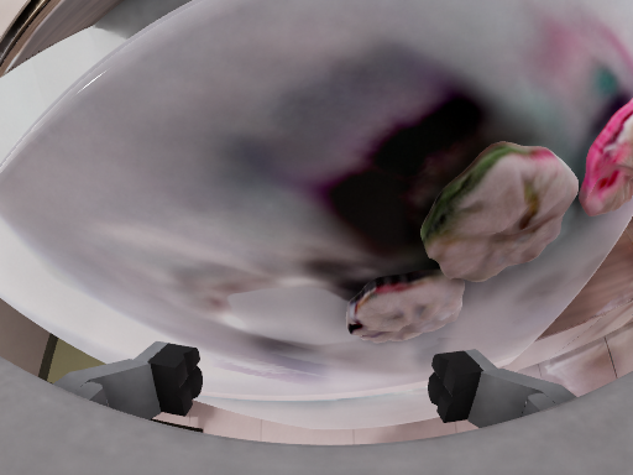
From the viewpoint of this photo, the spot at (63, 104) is 68 millimeters away.
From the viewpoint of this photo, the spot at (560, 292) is 187 millimeters away.
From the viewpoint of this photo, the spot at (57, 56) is 490 millimeters away.
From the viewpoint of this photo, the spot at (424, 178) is 99 millimeters away.
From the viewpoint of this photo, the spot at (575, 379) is 1069 millimeters away.
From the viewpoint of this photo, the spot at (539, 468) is 23 millimeters away.
